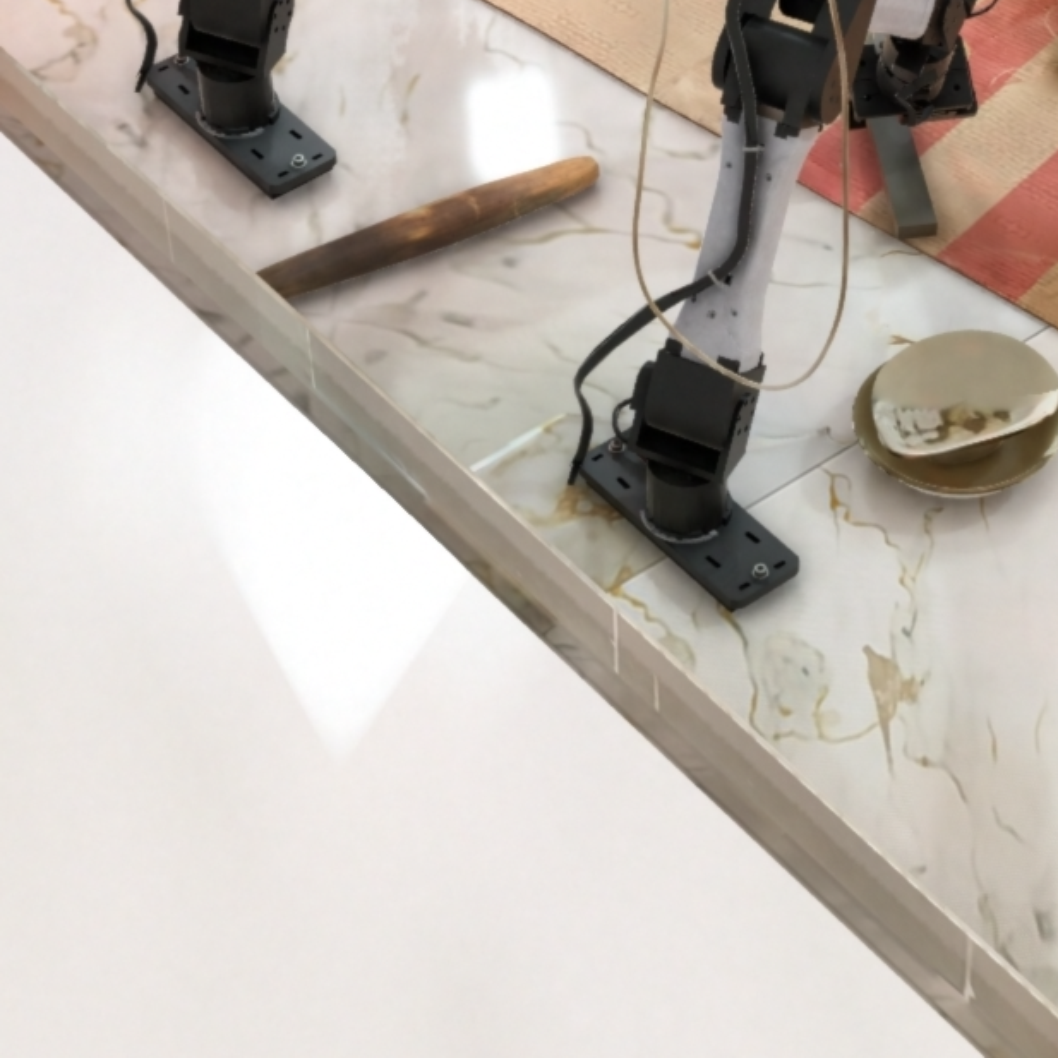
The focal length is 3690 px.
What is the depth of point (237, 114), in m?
3.145
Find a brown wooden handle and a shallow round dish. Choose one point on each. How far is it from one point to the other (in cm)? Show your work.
Brown wooden handle: at (412, 234), depth: about 307.8 cm
Shallow round dish: at (1014, 393), depth: about 294.0 cm
Gap across the image: about 51.5 cm
Depth gap = 307.8 - 294.0 = 13.8 cm
Straight-line distance = sqrt(gap across the image^2 + depth gap^2) = sqrt(51.5^2 + 13.8^2) = 53.3 cm
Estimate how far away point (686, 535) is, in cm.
285.0
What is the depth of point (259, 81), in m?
3.134
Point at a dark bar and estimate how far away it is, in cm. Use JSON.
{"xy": [899, 198], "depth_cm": 313.9}
